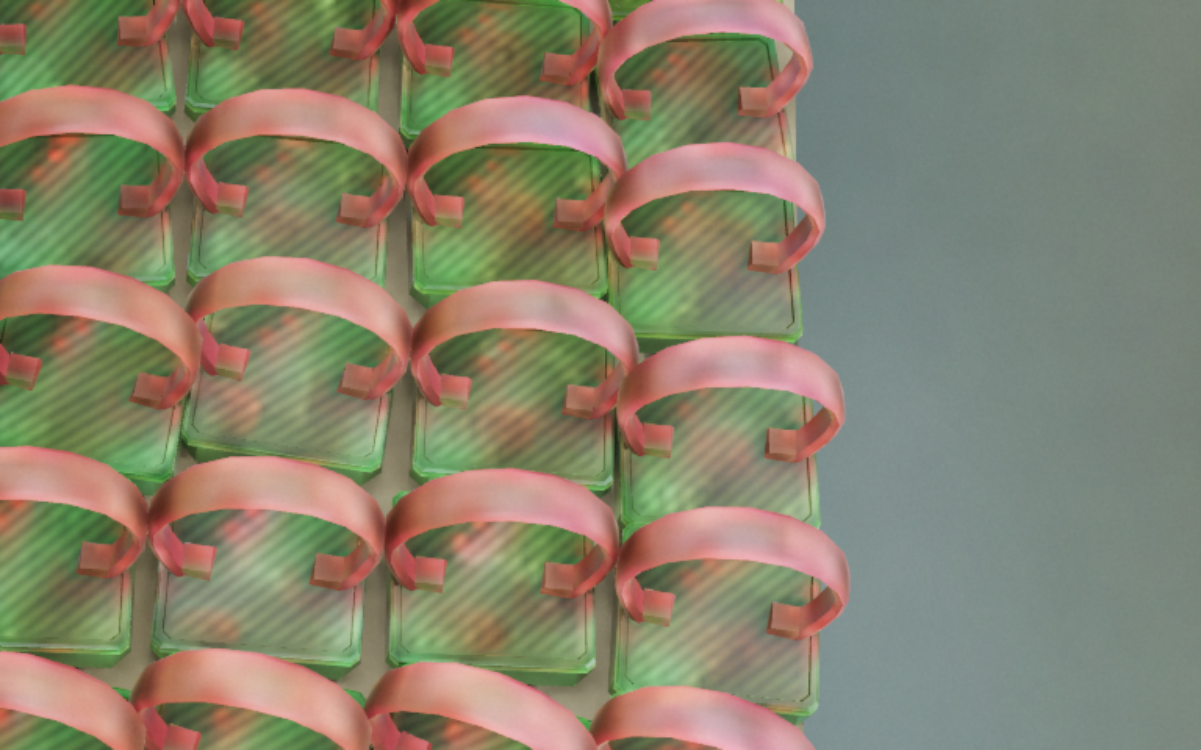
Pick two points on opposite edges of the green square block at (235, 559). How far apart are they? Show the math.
True size ≈ 4.6 cm
Endpoints: (152, 549), (367, 575)
Size in pixels = √((367 − 152)² + (575 − 549)²) = 217 px
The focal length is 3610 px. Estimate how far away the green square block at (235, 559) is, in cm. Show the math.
Distance from the camera = focal length × true size ÷ size in pixels = 3610 × 4.6 ÷ 217 = 76.5 cm
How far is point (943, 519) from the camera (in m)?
0.958
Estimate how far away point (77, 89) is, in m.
0.786
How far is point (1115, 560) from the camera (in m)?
0.958
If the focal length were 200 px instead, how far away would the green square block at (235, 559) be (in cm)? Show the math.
Distance from the camera = focal length × true size ÷ size in pixels = 200 × 4.6 ÷ 217 = 4.2 cm
